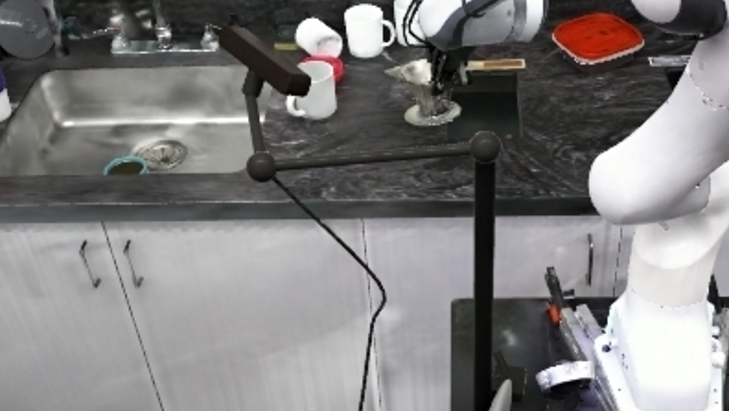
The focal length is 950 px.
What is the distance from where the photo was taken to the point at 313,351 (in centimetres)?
194.0

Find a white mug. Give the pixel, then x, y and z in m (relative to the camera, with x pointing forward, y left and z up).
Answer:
[310, 32], at (2.019, 0.114, 0.366)

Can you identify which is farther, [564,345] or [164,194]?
[164,194]

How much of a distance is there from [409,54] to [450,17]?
801mm

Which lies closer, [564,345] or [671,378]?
[671,378]

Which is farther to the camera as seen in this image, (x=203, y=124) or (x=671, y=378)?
(x=203, y=124)

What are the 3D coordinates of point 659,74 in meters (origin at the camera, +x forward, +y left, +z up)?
(1.910, -0.598, 0.265)

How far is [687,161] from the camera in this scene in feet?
3.614

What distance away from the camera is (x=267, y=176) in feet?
3.853

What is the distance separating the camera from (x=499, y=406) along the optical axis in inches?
51.92

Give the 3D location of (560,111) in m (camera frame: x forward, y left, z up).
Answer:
(1.834, -0.380, 0.182)

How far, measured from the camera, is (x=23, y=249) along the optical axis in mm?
1814

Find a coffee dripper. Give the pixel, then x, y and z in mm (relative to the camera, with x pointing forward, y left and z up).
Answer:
(431, 104), at (1629, -115, 174)

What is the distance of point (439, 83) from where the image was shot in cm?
156.2

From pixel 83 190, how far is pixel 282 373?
0.561 metres

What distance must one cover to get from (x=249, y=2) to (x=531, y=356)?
1.045 metres

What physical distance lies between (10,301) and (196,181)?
0.484 m

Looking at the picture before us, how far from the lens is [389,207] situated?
5.487 feet

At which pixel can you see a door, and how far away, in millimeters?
(69,399), 2088 millimeters

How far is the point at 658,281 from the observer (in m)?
1.268
